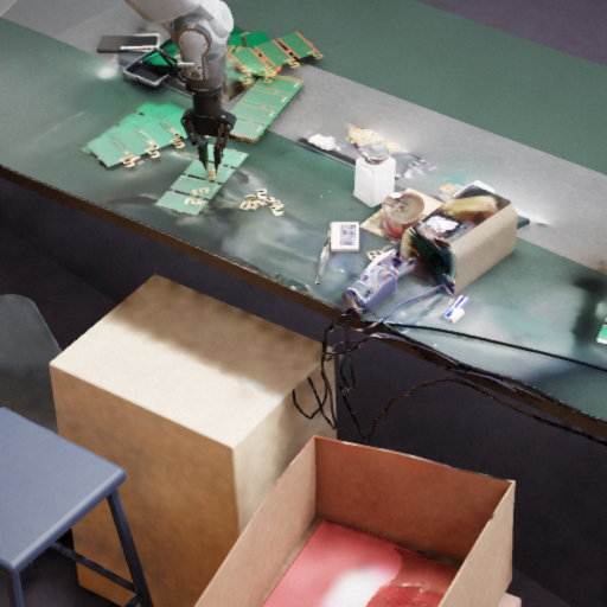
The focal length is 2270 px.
Please tell me the depth of the brown box @ (492, 221) as seen from the camera. Use meters. Tell me briefly.
Looks like 3.66 m.
Compare the depth of the spot at pixel (174, 307) and the spot at pixel (174, 267); which is closer to the camera? Tell me briefly.
The spot at pixel (174, 307), I think.
Say whether the green boards @ (251, 58) is located less than 3 m from the camera that shot this. Write 1 for yes and 0 for no.
0
quick q: the stool @ (29, 493) under 6.3 m from the cam? Write 1 for yes and 0 for no.
1
